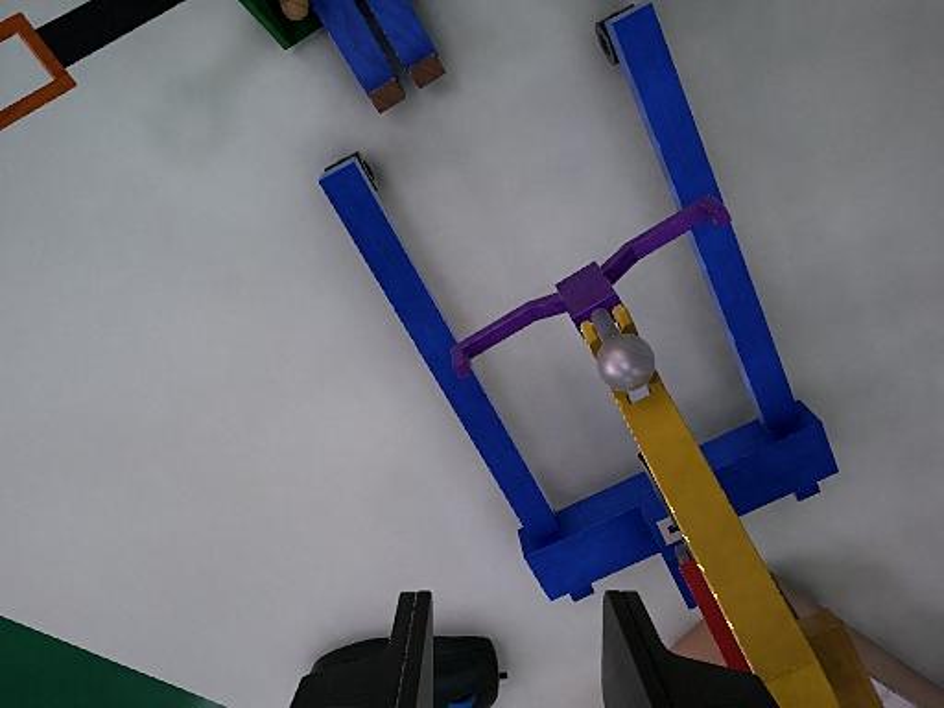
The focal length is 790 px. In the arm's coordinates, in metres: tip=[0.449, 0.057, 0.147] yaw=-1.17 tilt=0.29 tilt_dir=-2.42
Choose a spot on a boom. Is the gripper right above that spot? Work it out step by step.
Boom: pixel (799, 673)
Spot straight below the gripper: (465, 372)
Error right in the image ≈ 0.056 m
Error up in the image ≈ -0.016 m
Image right, in the arm's axes = (cos(yaw), sin(yaw)) = (cos(-1.17), sin(-1.17)) = (0.390, -0.921)
Image up, in the arm's axes = (-sin(yaw), cos(yaw)) = (0.921, 0.390)
Move = error right × image right + error up × image up = 0.056 × (0.390, -0.921) + (-0.016) × (0.921, 0.390) = (0.007, -0.058) m
New position = tip + move = (0.449, 0.057) + (0.007, -0.058) = (0.456, -0.001) m
Distance to move = √(0.007² + (-0.058)²) = 0.058 m
Lined up (within 0.02 m)? 0.058 ≥ 0.02, so no
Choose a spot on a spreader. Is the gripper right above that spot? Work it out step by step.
Spreader: pixel (590, 297)
Spot straight below the gripper: (465, 372)
Error right in the image ≈ 0.034 m
Error up in the image ≈ 0.027 m
Image right, in the arm's axes = (cos(yaw), sin(yaw)) = (cos(-1.17), sin(-1.17)) = (0.390, -0.921)
Image up, in the arm's axes = (-sin(yaw), cos(yaw)) = (0.921, 0.390)
Move = error right × image right + error up × image up = 0.034 × (0.390, -0.921) + 0.027 × (0.921, 0.390) = (0.038, -0.021) m
New position = tip + move = (0.449, 0.057) + (0.038, -0.021) = (0.487, 0.036) m
Distance to move = √(0.038² + (-0.021)²) = 0.043 m
Lined up (within 0.02 m)? 0.043 ≥ 0.02, so no
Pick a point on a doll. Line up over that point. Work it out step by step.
Doll: pixel (347, 15)
Spot straight below the gripper: (465, 372)
Error right in the image ≈ -0.034 m
Error up in the image ≈ 0.094 m
Image right, in the arm's axes = (cos(yaw), sin(yaw)) = (cos(-1.17), sin(-1.17)) = (0.390, -0.921)
Image up, in the arm's axes = (-sin(yaw), cos(yaw)) = (0.921, 0.390)
Move = error right × image right + error up × image up = -0.034 × (0.390, -0.921) + 0.094 × (0.921, 0.390) = (0.073, 0.068) m
New position = tip + move = (0.449, 0.057) + (0.073, 0.068) = (0.522, 0.125) m
Distance to move = √(0.073² + 0.068²) = 0.100 m
Lined up before the move (within 0.02 m)? 0.100 ≥ 0.02, so no
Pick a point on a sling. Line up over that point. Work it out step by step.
Sling: pixel (69, 37)
Spot straight below the gripper: (465, 372)
Error right in the image ≈ -0.112 m
Error up in the image ≈ 0.090 m
Image right, in the arm's axes = (cos(yaw), sin(yaw)) = (cos(-1.17), sin(-1.17)) = (0.390, -0.921)
Image up, in the arm's axes = (-sin(yaw), cos(yaw)) = (0.921, 0.390)
Move = error right × image right + error up × image up = -0.112 × (0.390, -0.921) + 0.090 × (0.921, 0.390) = (0.039, 0.138) m
New position = tip + move = (0.449, 0.057) + (0.039, 0.138) = (0.488, 0.195) m
Distance to move = √(0.039² + 0.138²) = 0.143 m
Lined up before the move (within 0.02 m)? 0.143 ≥ 0.02, so no
